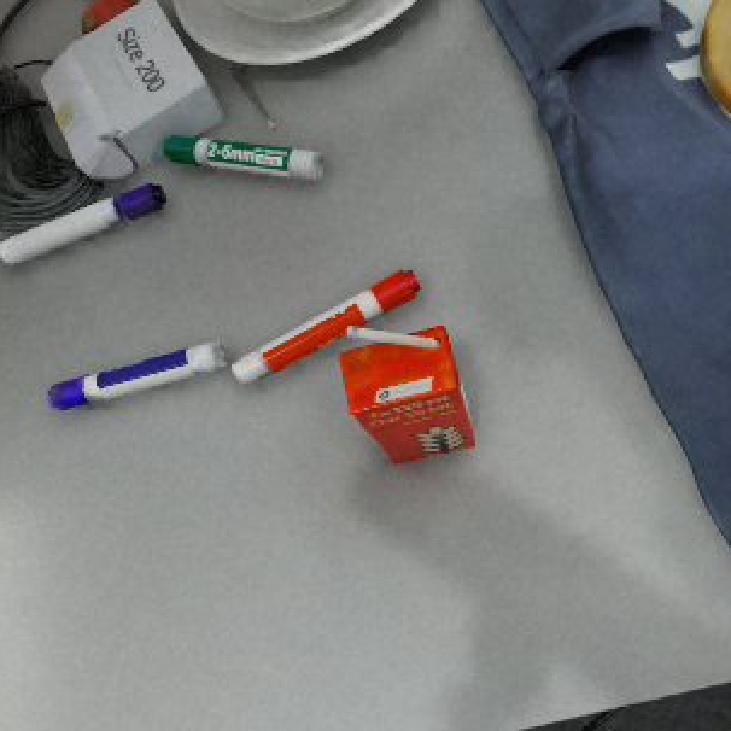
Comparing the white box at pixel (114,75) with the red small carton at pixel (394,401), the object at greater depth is the white box.
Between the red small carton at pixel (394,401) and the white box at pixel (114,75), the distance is 37.5 cm.
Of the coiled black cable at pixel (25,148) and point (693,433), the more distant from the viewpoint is the coiled black cable at pixel (25,148).
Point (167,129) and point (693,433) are 40.1 cm apart.
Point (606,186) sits 40.3 cm from the camera.
